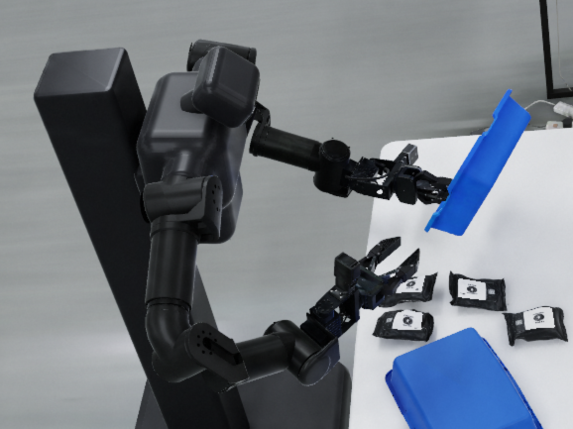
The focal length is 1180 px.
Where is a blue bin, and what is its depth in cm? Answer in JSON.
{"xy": [472, 196], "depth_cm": 250.6}
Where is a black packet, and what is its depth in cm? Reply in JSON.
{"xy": [541, 316], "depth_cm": 253.1}
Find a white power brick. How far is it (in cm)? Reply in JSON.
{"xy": [571, 110], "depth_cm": 420.4}
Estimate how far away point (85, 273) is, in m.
4.118
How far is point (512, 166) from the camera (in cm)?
295.8
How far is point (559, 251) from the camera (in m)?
2.715
